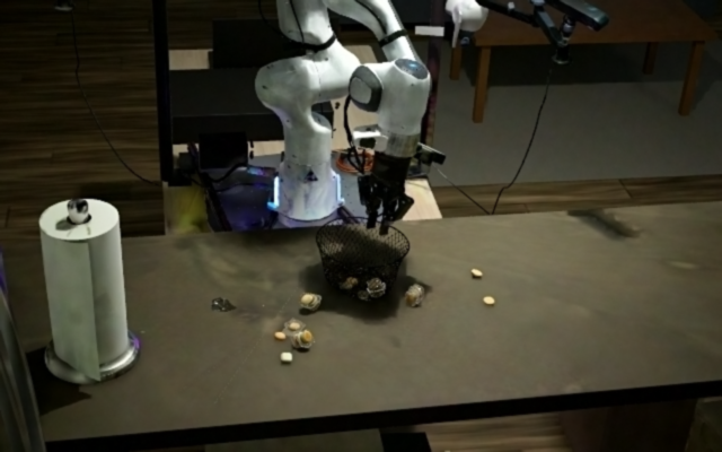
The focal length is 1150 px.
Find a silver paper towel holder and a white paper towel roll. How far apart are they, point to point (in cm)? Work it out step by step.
Silver paper towel holder: pixel (117, 365), depth ≈ 214.4 cm
White paper towel roll: pixel (73, 289), depth ≈ 202.4 cm
Offset across the image ≈ 15.7 cm
Depth offset = 214.4 − 202.4 = 12.0 cm
Total distance = √(offset across the image² + depth offset²) = √(15.7² + 12.0²) = 19.8 cm
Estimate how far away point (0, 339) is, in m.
1.509
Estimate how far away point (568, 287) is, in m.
2.459
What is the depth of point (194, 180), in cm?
289.8
